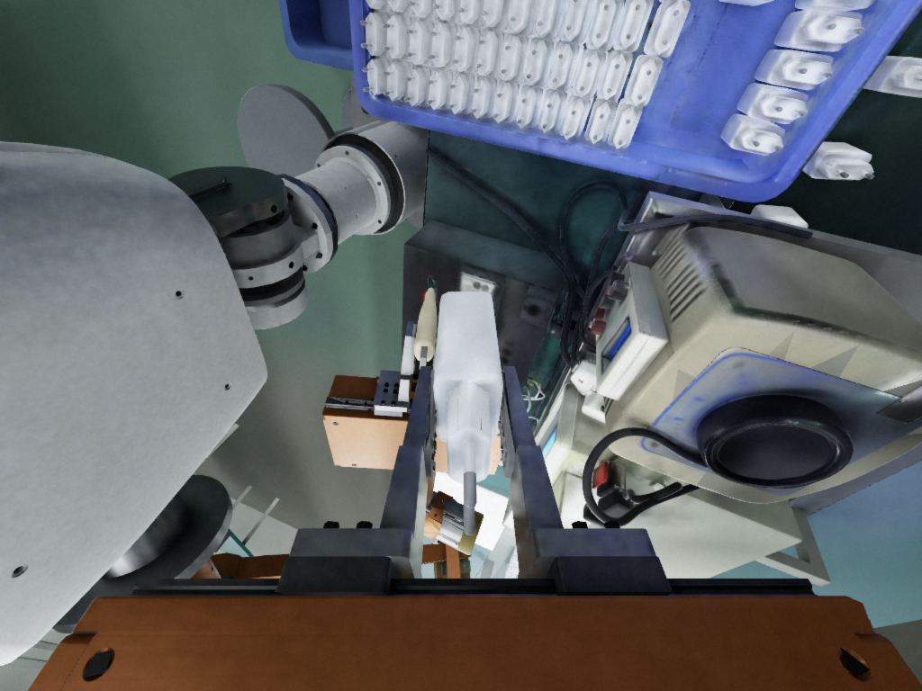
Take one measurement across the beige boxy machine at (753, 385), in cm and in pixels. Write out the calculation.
Real size ≈ 23.5 cm
Endpoints: (723, 494), (794, 244)
Size in pixels = √((794 − 723)² + (494 − 244)²) = 260 px
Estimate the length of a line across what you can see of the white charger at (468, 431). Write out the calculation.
Real size ≈ 9.3 cm
Endpoints: (468, 291), (468, 535)
Size in pixels = 535 − 291 = 244 px
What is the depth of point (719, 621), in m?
0.067
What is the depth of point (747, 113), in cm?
34.3
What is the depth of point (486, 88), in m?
0.381
